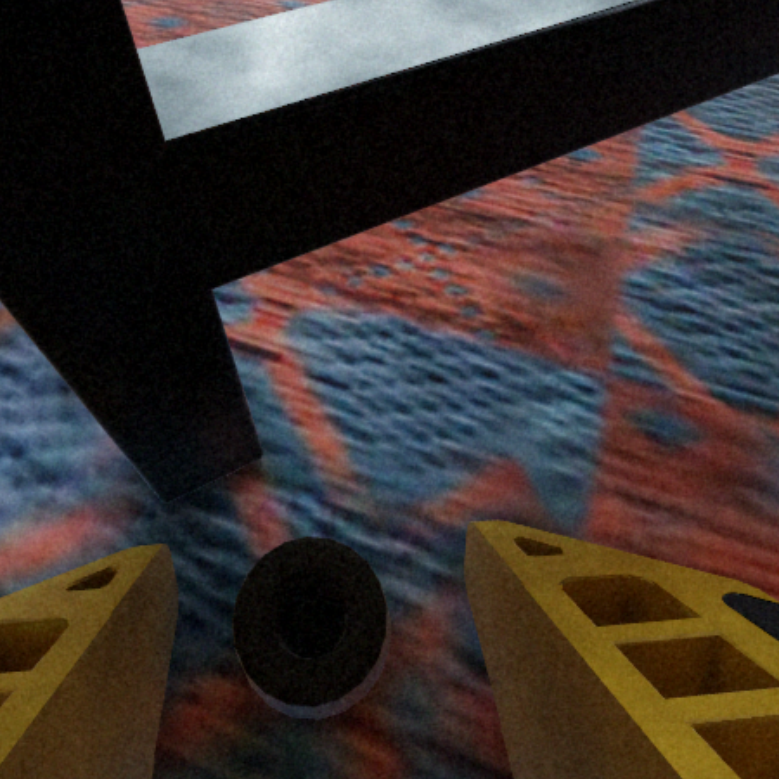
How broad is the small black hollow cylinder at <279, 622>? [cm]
About 2.3 cm.
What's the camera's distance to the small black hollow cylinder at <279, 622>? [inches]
Estimated at 3.5 in.
